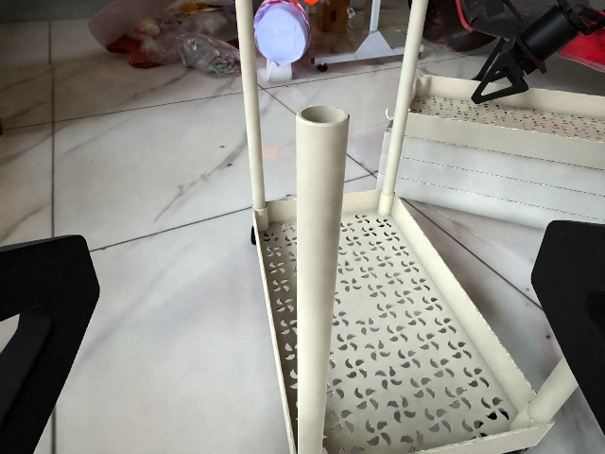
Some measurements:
[INFO] dist the metal rack at <366, 49> to the spot at <25, 337>: 1.273 m
[INFO] camera-nearest of the spot at <463, 34> and the spot at <473, 204>: the spot at <473, 204>
[INFO] the spot at <439, 401> to the stacked tray at <438, 151> straight line: 0.361 m
[INFO] the spot at <500, 428> distance from viewpoint: 0.306 m
[INFO] front-most of the metal rack at <366, 49>, the stacked tray at <438, 151>: the stacked tray
[INFO] nearer to lens (the spot at <25, 337> / the spot at <414, 317>): the spot at <25, 337>
[INFO] the spot at <439, 401> depth estimate: 0.324 m
